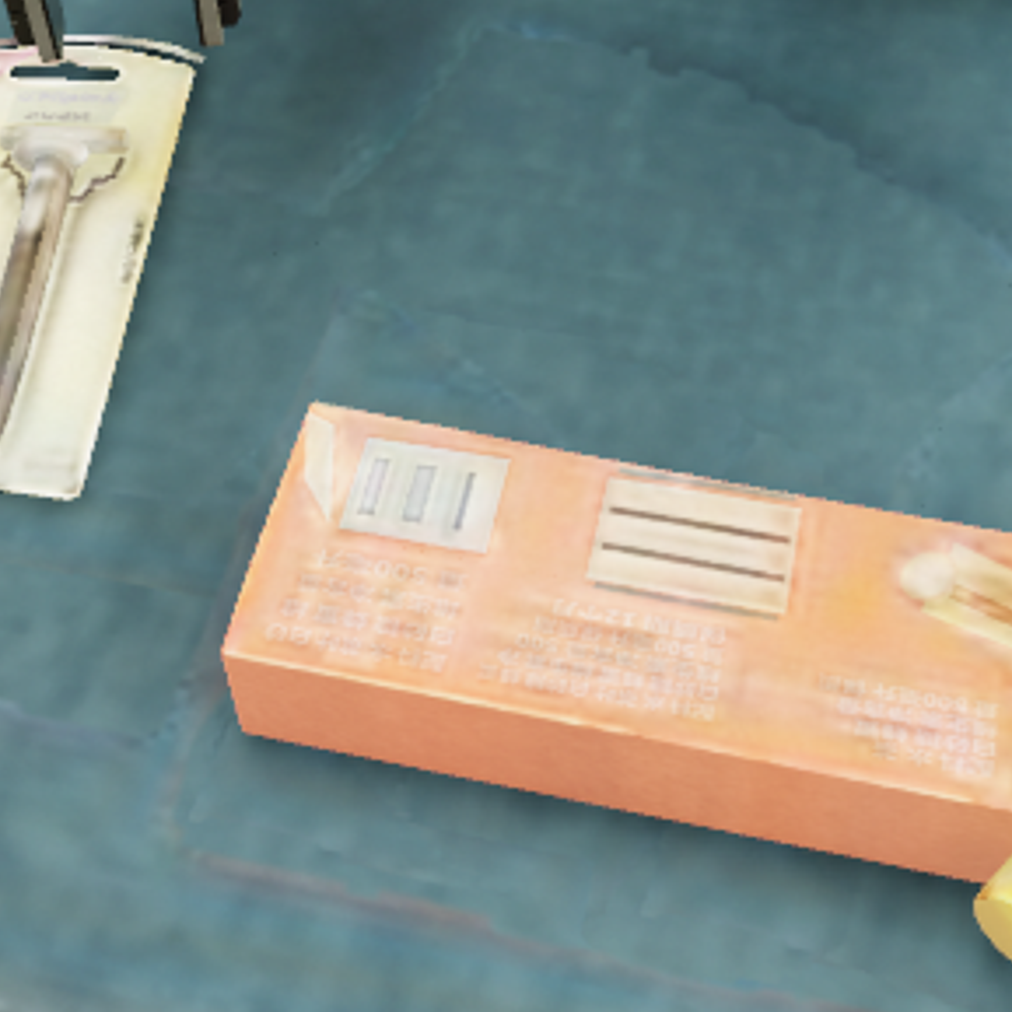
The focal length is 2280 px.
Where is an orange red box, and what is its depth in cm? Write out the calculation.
Position in the image: (628, 642)
Endpoints: (621, 808), (683, 476)
Size in pixels = √((683 - 621)² + (808 - 476)²) = 338 px
Real size ≈ 9.7 cm
Depth = focal length × real size / size in pixels = 2280 × 9.7 / 338 = 65.4 cm
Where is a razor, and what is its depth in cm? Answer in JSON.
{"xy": [47, 320], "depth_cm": 77.6}
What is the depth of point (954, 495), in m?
0.701
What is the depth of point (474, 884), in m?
0.661
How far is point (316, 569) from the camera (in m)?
0.660
